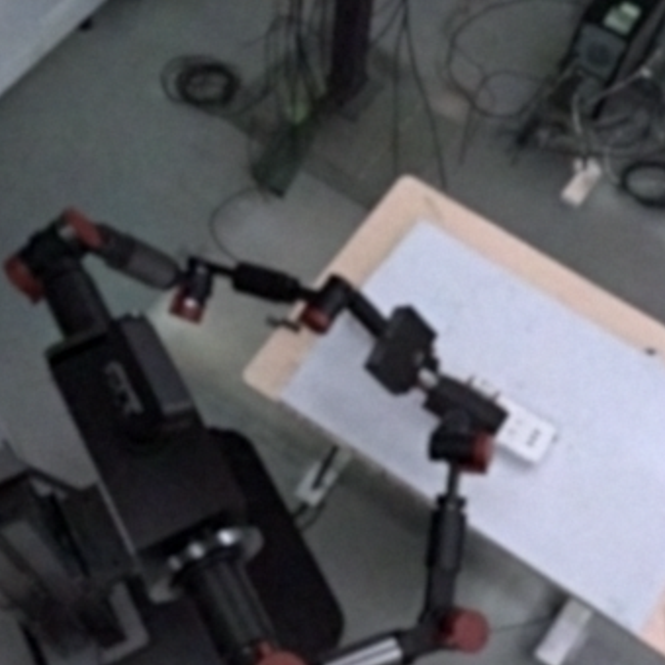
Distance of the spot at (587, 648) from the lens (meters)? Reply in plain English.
Around 2.37 m.

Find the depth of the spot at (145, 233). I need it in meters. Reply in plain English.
I'd estimate 2.84 m.

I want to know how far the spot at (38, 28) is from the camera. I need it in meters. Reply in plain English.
It's 2.89 m away.

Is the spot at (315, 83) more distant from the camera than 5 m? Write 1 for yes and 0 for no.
0

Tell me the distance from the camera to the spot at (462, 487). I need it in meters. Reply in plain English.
That's 1.87 m.

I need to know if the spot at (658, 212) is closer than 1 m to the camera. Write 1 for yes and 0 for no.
0

